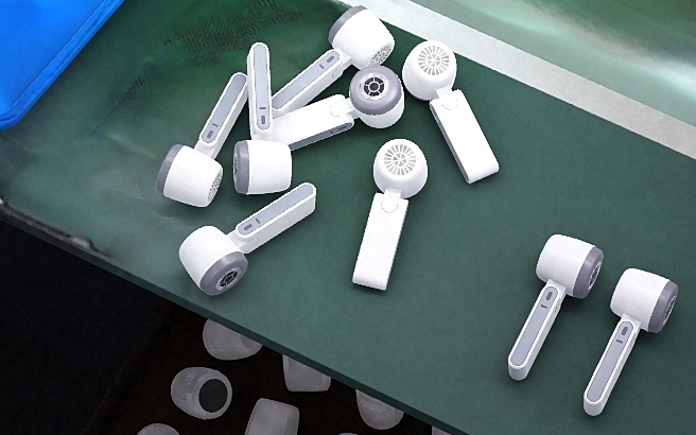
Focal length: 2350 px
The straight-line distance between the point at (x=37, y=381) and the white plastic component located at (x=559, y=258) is 4 ft.
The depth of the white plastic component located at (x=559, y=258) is 8 ft.
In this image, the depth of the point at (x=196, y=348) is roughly 10 ft.
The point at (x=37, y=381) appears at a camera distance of 11 ft.
